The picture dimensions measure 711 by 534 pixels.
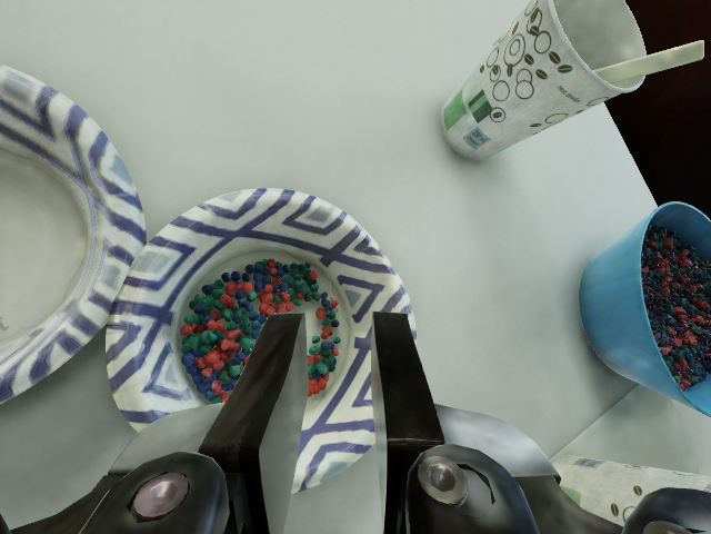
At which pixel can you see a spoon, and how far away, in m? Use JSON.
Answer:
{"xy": [629, 66], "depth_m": 0.223}

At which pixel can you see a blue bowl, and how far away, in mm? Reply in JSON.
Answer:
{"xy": [620, 306], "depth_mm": 278}

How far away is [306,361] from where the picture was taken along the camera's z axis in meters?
0.08

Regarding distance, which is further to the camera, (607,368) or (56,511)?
(607,368)

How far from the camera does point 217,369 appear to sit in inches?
7.45

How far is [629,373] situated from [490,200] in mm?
182

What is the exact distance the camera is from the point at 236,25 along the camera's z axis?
242 mm

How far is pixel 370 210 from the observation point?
10.13 inches

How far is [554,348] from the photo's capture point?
307 millimetres

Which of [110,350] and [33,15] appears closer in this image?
[110,350]

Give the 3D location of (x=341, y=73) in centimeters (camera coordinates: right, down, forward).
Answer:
(-1.0, -14.3, 27.1)

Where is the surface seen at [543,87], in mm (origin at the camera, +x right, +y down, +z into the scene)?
(114, -109, 220)

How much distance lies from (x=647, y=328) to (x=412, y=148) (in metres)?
0.21

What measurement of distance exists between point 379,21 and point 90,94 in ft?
0.72

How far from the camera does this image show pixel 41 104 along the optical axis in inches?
6.12

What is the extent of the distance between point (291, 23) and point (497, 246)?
0.757ft

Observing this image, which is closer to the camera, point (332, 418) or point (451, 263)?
point (332, 418)

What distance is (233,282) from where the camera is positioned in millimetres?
207

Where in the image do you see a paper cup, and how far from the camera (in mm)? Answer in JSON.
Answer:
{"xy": [556, 72], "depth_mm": 210}

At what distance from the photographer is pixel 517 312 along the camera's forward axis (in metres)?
0.30
